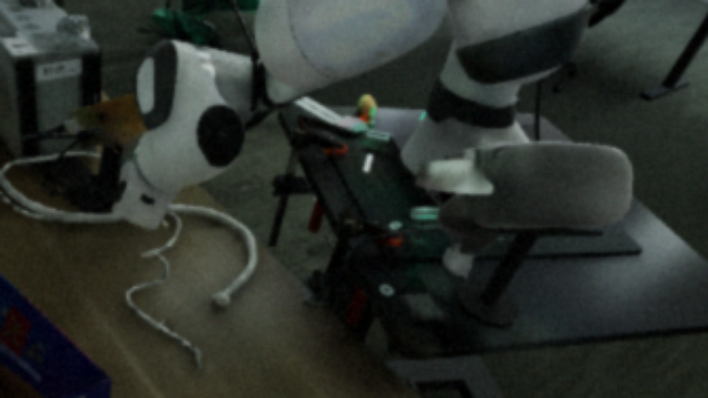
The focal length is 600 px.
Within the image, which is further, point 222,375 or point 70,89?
point 70,89

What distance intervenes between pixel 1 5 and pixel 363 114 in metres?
0.664

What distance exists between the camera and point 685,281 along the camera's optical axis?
1027mm

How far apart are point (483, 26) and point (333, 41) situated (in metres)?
0.122

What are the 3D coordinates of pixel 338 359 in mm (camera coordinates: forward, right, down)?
(814, -28, 218)

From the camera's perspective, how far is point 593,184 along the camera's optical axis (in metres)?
0.710

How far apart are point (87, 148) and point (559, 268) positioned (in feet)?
2.618

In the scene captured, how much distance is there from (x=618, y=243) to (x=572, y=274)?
138 mm

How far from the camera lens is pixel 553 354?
199.3cm

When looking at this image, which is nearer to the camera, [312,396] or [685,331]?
[312,396]

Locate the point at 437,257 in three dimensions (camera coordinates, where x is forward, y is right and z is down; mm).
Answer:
(883, 109, 84)

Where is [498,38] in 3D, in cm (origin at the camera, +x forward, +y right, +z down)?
(51.8, 11.1, -13.0)

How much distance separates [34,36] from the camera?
88.0cm

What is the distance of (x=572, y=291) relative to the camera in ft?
3.027

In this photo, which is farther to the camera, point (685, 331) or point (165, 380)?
point (685, 331)

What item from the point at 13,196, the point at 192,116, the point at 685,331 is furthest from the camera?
the point at 685,331

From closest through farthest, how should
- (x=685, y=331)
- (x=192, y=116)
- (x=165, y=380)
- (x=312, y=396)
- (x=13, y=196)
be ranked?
(x=192, y=116) → (x=165, y=380) → (x=312, y=396) → (x=13, y=196) → (x=685, y=331)

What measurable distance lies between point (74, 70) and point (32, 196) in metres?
0.214

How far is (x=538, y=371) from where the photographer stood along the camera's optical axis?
1913 millimetres

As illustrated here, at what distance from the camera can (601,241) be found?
103.7 cm

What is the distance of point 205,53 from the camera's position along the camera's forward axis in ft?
2.365

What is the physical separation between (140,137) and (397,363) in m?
0.855

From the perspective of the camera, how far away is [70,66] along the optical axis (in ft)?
2.926
